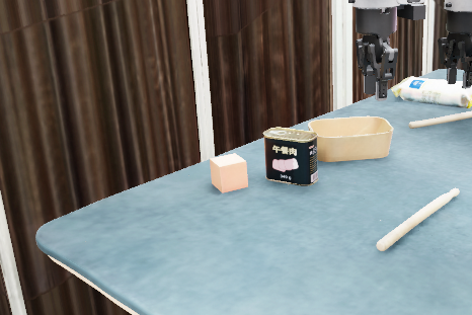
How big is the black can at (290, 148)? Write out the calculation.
Physical size ≈ 10.2 cm
Edge pixels: (290, 128), (290, 184)
Apparent size = 184 − 128 = 56 px
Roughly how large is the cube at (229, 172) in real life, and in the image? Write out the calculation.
Physical size ≈ 6.7 cm
Edge pixels: (211, 176), (247, 169)
Apparent size = √((247 − 211)² + (176 − 169)²) = 37 px
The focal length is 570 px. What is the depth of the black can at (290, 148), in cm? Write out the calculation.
Depth = focal length × physical size ÷ apparent size = 570 × 10.2 ÷ 56 = 103.8 cm
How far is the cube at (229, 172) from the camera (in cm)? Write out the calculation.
Depth = focal length × physical size ÷ apparent size = 570 × 6.7 ÷ 37 = 103.2 cm
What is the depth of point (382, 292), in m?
0.708
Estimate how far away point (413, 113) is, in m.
1.407
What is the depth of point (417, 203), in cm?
94.0
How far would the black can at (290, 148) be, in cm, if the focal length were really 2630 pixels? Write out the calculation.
Depth = focal length × physical size ÷ apparent size = 2630 × 10.2 ÷ 56 = 479.0 cm
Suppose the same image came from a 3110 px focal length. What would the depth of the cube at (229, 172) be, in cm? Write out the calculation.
Depth = focal length × physical size ÷ apparent size = 3110 × 6.7 ÷ 37 = 563.2 cm
